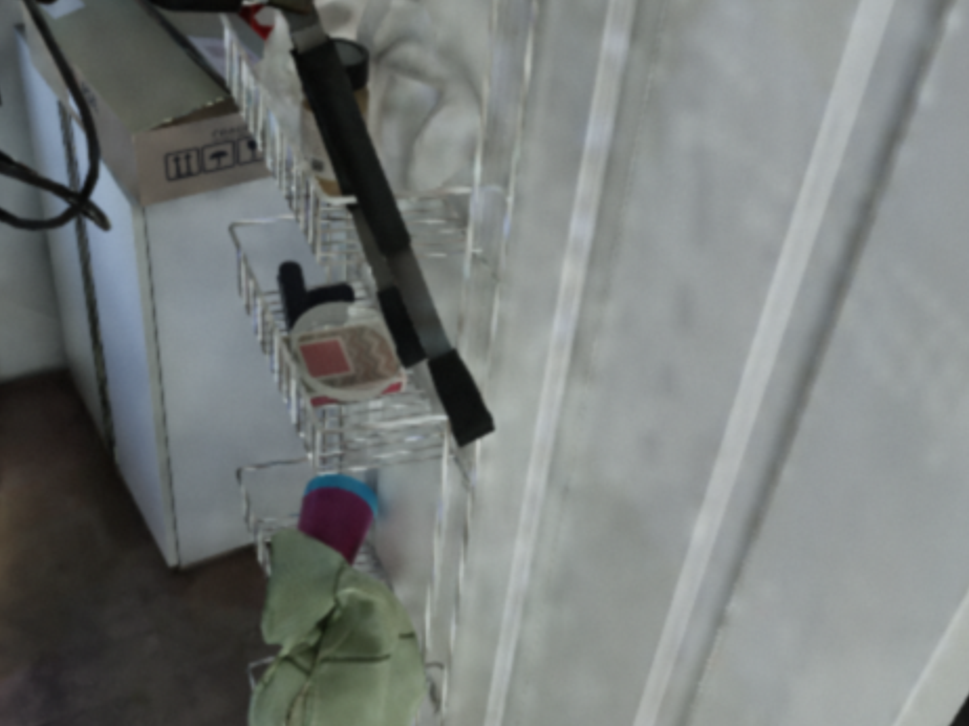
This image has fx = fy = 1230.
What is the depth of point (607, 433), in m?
0.72
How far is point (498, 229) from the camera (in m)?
0.81
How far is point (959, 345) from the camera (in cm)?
43.6
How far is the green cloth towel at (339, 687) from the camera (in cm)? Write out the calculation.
True span ≈ 14.3 cm
Edges: (262, 677), (423, 698)
Apparent span = √((423 - 262)² + (698 - 677)²) = 162 px
Depth = focal length × true span / apparent span = 1230 × 14.3 / 162 = 108.6 cm
